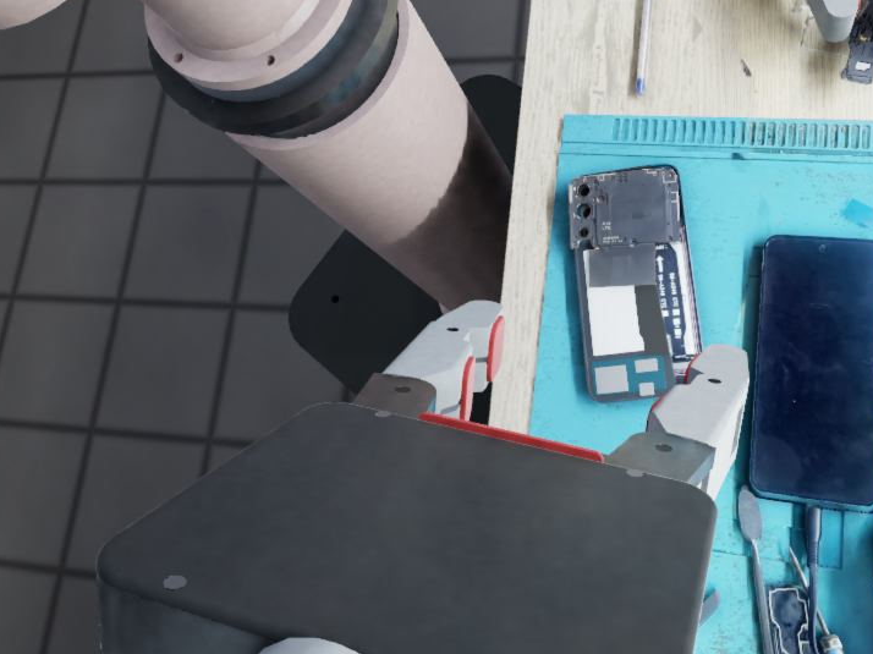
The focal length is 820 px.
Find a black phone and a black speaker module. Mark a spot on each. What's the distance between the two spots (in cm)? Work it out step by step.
Black phone: pixel (801, 456), depth ≈ 48.4 cm
Black speaker module: pixel (867, 26), depth ≈ 53.7 cm
Gap across the image ≈ 27.7 cm
Depth gap = 53.7 − 48.4 = 5.3 cm
Distance = √(gap across the image² + depth gap²) = √(27.7² + 5.3²) = 28.2 cm
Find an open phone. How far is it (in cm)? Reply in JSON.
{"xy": [643, 355], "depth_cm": 52.6}
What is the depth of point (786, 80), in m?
0.565
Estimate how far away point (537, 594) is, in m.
0.199
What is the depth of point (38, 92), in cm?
173.9
